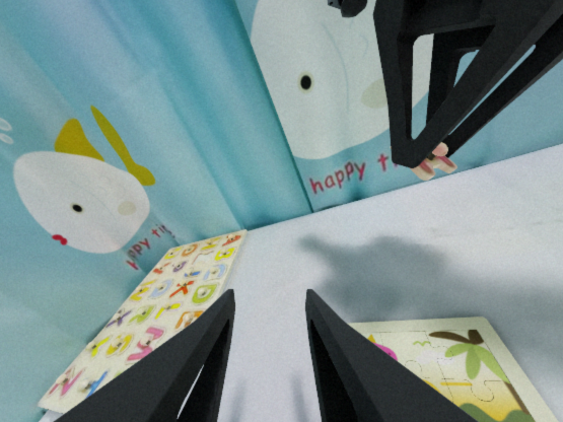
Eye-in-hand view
sideways alignment to the wooden alphabet peg board at pixel (x=112, y=363): left: 7.8 inches
Fingers up or down in cam image for the wooden alphabet peg board at pixel (x=112, y=363): down
lateral correction for the spot at pixel (x=545, y=215): right
